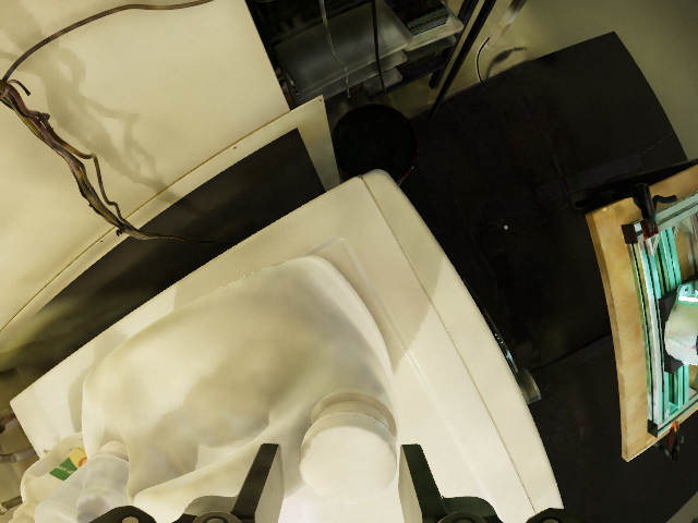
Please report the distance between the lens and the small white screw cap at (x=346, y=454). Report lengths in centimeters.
Roughly 10.5 centimeters.

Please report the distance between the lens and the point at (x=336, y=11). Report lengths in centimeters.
Roughly 74.3 centimeters.

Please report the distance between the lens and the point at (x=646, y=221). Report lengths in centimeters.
Roughly 51.9 centimeters.

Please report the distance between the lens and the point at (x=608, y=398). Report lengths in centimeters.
Roughly 136.0 centimeters.

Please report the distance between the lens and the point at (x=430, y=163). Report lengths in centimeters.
Roughly 136.9 centimeters.

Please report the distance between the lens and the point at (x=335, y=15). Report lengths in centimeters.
Roughly 75.9 centimeters.

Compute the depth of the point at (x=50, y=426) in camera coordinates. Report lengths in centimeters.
Roughly 36.8 centimeters.

